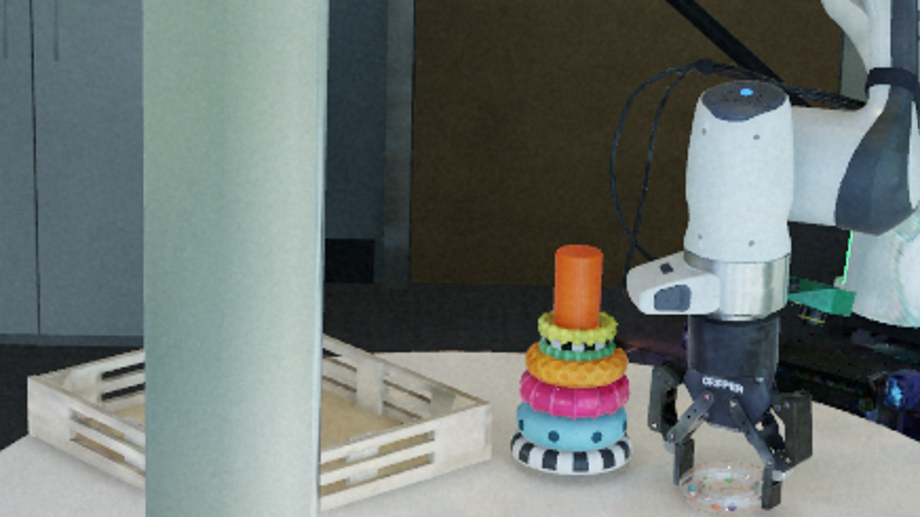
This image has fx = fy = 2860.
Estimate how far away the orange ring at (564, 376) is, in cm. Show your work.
Real size ≈ 8.7 cm
Opposite edges: (525, 363), (626, 368)
Apparent size = √((626 − 525)² + (368 − 363)²) = 101 px
Distance = focal length × real size ÷ apparent size = 2860 × 8.7 ÷ 101 = 246.4 cm
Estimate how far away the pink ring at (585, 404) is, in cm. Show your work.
Real size ≈ 9.4 cm
Opposite edges: (519, 392), (628, 399)
Apparent size = √((628 − 519)² + (399 − 392)²) = 109 px
Distance = focal length × real size ÷ apparent size = 2860 × 9.4 ÷ 109 = 246.6 cm
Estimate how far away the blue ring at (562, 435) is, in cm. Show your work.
Real size ≈ 9.5 cm
Opposite edges: (517, 424), (626, 431)
Apparent size = √((626 − 517)² + (431 − 424)²) = 109 px
Distance = focal length × real size ÷ apparent size = 2860 × 9.5 ÷ 109 = 249.3 cm
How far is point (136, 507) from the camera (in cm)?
238.8
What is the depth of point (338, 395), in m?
2.639
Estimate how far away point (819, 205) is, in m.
2.366
